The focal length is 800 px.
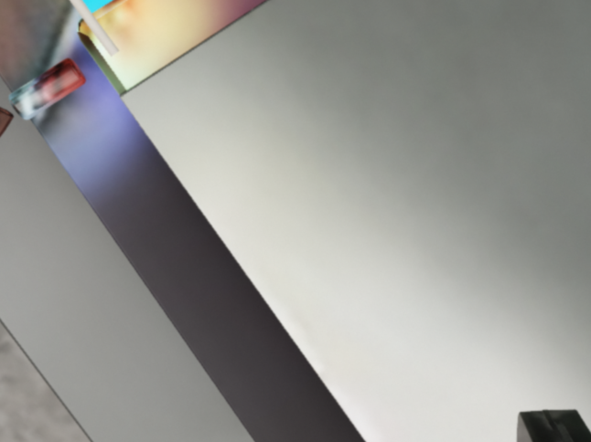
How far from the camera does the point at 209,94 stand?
28.1 cm

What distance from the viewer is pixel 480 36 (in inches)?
11.79

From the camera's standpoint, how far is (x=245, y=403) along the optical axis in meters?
0.36

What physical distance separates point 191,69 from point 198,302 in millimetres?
110

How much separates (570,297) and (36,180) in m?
0.26

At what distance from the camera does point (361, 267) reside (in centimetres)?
31.0

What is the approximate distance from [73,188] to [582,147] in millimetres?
246

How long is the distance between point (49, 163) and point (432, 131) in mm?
202

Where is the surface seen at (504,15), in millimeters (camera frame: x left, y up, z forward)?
(-79, 78, 300)

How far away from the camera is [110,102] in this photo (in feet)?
1.04

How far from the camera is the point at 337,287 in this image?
1.016ft

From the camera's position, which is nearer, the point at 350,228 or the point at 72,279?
the point at 350,228

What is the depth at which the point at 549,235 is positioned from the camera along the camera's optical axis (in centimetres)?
32.7

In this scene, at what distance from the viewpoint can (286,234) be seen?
0.30 metres

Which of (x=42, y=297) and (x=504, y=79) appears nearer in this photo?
(x=504, y=79)

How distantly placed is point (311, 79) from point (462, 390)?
0.15 metres

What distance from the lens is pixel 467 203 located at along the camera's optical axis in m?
0.31

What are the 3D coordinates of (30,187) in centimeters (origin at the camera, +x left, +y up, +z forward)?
(13.1, 1.6, 40.7)

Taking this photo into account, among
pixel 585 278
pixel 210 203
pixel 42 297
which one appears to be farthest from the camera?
pixel 42 297

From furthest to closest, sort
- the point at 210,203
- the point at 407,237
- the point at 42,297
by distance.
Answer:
the point at 42,297 → the point at 407,237 → the point at 210,203

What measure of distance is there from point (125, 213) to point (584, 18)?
197 millimetres

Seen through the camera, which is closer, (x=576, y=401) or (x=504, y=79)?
(x=504, y=79)

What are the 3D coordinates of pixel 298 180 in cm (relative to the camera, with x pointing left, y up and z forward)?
(-0.1, 1.5, 29.6)
